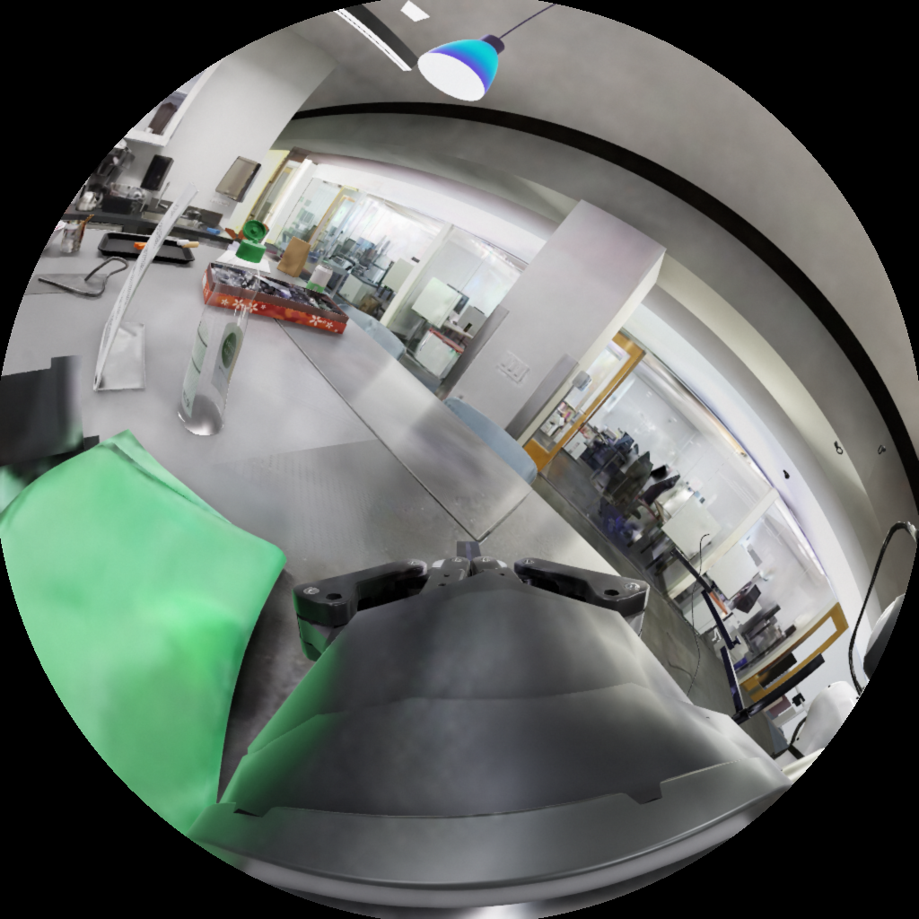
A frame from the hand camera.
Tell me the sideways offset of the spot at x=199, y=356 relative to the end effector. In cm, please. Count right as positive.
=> -28.0
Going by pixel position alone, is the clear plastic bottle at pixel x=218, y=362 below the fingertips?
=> no
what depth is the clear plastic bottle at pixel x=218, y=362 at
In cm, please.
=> 25.5
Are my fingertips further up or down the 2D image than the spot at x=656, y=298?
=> down
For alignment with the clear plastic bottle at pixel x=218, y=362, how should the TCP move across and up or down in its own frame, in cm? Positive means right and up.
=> (-25.3, 15.8)
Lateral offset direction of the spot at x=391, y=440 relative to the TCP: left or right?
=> left
